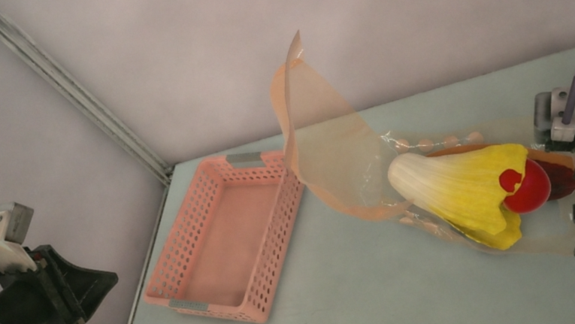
**In this image, which is closer: the red fake apple seen at column 534, row 189 or the pink plastic basket seen at column 240, row 230? Use a full sentence.**
The nearer to the camera, of the red fake apple seen at column 534, row 189 and the pink plastic basket seen at column 240, row 230, is the red fake apple.

**Quick one: the surface at column 370, row 229 nearer the lens than the surface at column 446, row 297? (Y/N)**
N

**Checking: how far is the surface at column 559, row 126 from my camera right now? Round it. Use a full sentence.**
The image puts the surface at column 559, row 126 at a depth of 0.37 m.

**Depth to the surface at column 419, row 167, please. Round it. Use a full sentence.**
From the viewpoint of this photo, the surface at column 419, row 167 is 0.69 m away.

**Let me know the depth of the surface at column 536, row 216. Round it. Use a full sentence.**
From the viewpoint of this photo, the surface at column 536, row 216 is 0.66 m away.

**Of the surface at column 438, row 251 and the surface at column 531, row 192, which has the smaller depth? Use a full sentence.**
In the comparison between the surface at column 438, row 251 and the surface at column 531, row 192, the closer to the camera is the surface at column 531, row 192.

